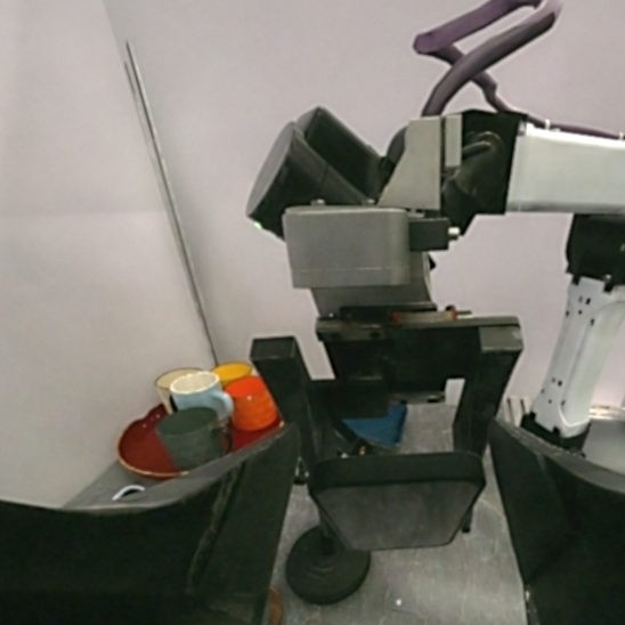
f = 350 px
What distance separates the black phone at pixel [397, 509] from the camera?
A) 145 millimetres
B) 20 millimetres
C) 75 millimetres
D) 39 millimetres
A) 145 millimetres
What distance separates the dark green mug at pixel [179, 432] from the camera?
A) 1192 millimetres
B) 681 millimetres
B) 681 millimetres
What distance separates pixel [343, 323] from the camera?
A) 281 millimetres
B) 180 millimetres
B) 180 millimetres
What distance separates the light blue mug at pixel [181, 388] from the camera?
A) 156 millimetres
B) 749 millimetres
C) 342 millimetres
B) 749 millimetres
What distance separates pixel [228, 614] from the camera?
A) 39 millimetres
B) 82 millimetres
B) 82 millimetres
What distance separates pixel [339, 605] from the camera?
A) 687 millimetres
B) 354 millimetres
B) 354 millimetres
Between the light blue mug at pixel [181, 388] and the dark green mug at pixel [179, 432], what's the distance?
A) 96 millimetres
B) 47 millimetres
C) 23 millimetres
A) 96 millimetres
